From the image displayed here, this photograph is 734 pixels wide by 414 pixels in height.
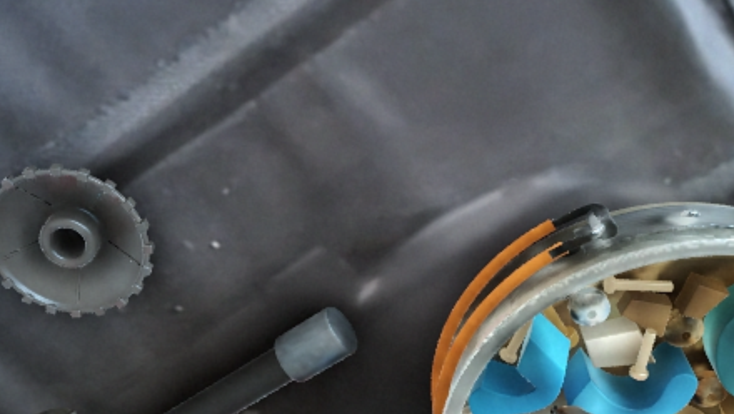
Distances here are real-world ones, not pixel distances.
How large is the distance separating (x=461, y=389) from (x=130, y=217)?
0.372 feet

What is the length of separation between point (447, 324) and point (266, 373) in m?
0.063

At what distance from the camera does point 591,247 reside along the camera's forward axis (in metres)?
0.248

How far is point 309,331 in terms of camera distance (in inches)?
11.18

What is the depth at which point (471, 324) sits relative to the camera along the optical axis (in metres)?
0.261

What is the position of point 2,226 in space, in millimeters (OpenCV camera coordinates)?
(-114, 6, 270)

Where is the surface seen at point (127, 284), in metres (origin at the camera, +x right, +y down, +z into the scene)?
(-0.077, 0.025, 0.277)

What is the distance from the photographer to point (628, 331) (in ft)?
0.929

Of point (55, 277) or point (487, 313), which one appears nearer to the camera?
point (487, 313)

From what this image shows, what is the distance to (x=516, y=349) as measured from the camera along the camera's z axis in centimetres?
29.3

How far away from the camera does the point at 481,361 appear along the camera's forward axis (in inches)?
9.87

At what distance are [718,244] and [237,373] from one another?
0.160 metres

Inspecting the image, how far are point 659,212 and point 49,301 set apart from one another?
0.193 meters

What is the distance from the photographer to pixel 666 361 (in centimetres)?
28.7

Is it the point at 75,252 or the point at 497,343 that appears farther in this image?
the point at 75,252

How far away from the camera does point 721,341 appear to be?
277 mm
